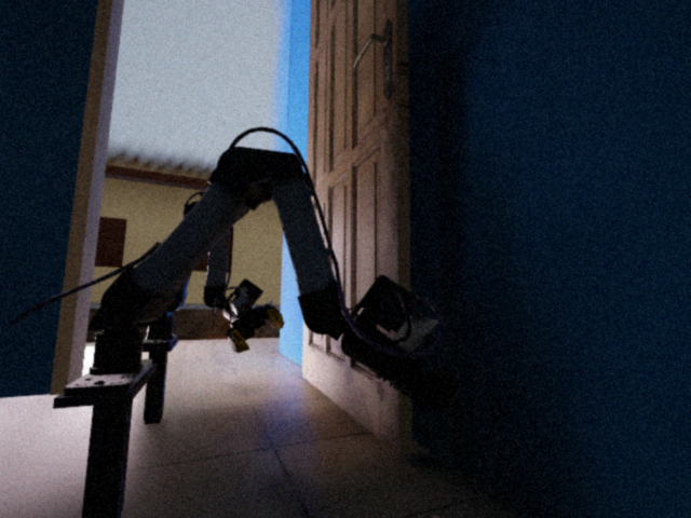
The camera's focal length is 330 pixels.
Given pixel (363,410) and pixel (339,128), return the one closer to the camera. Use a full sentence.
Out of pixel (363,410) and pixel (339,128), closest to the camera is pixel (363,410).

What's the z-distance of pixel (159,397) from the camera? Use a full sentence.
In camera coordinates, pixel (159,397) has a depth of 90.4 cm.

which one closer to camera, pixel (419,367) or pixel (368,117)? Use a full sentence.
Of pixel (419,367) and pixel (368,117), the one in front from the camera's view is pixel (419,367).

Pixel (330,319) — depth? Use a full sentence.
The picture puts pixel (330,319) at a depth of 46.6 cm.

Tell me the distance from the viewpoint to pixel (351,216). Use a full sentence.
Relative to the camera, pixel (351,216) sits at a depth of 100.4 cm.

